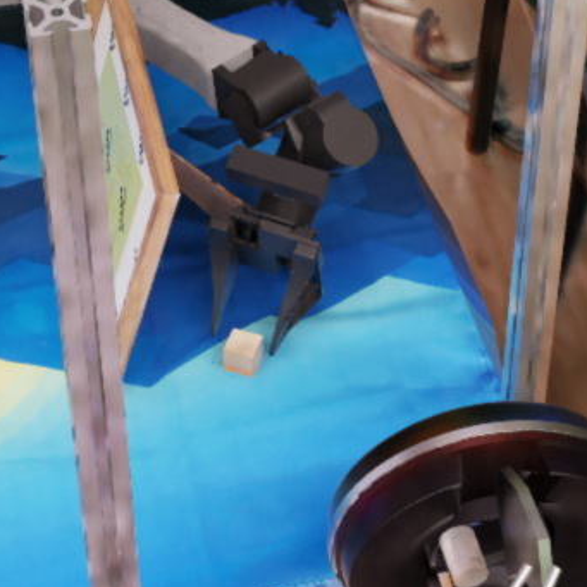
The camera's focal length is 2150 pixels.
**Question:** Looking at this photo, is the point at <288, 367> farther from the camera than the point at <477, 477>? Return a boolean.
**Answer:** True

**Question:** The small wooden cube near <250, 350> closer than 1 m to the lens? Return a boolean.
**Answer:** False

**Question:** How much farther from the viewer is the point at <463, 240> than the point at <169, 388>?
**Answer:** Approximately 1.17 m.

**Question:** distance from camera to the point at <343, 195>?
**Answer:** Looks like 2.18 m.

